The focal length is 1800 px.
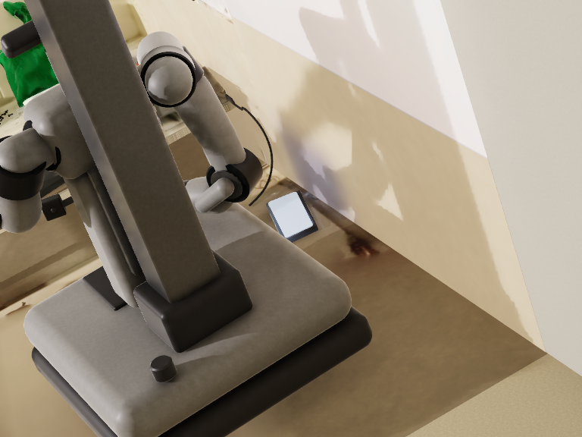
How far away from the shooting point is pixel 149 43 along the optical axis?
312.7 cm

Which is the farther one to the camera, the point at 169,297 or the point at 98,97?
the point at 169,297

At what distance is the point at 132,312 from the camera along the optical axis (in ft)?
10.535

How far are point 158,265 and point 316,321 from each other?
29.8cm

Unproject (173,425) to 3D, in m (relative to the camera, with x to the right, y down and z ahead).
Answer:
(-0.197, 0.349, 3.039)

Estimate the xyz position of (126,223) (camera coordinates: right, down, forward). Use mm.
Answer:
(-273, 8, 3007)

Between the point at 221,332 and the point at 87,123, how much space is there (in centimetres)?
45.0

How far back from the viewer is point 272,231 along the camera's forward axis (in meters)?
3.299

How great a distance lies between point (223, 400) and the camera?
10.057 feet

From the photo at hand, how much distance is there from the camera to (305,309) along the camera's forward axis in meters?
3.082

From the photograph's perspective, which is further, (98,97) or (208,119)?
(208,119)

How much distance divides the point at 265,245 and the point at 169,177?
1.194ft

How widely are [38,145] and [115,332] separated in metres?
0.391

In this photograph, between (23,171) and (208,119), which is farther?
(208,119)

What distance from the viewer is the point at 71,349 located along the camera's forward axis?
3.176 meters

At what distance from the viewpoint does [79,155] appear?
301.1 centimetres

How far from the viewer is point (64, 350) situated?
10.458 feet
